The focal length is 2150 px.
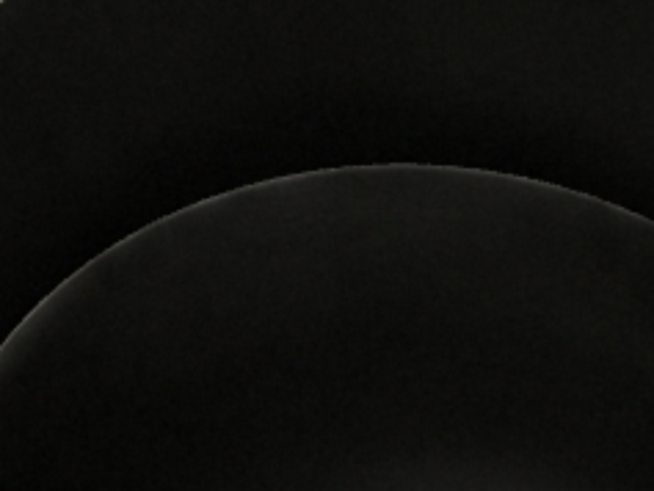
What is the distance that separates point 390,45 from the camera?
101 millimetres

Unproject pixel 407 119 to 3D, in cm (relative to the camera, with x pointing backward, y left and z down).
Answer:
(-10.1, -0.4, -0.6)

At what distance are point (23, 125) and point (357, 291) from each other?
2.7 cm

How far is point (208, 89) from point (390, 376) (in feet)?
0.08

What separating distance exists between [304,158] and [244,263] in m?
0.02

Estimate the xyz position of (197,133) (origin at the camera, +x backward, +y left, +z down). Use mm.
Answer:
(-102, 6, -5)

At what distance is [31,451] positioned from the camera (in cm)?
8.7

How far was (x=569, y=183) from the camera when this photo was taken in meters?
0.10

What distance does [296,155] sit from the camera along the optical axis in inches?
3.98

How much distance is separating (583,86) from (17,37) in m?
0.03

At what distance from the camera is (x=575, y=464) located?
8.4 centimetres

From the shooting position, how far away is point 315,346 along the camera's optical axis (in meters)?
0.08

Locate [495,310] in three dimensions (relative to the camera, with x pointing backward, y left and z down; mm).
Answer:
(-84, -7, 3)

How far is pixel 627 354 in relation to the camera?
85 millimetres

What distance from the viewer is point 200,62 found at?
0.10 meters

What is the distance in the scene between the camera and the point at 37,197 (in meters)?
0.10
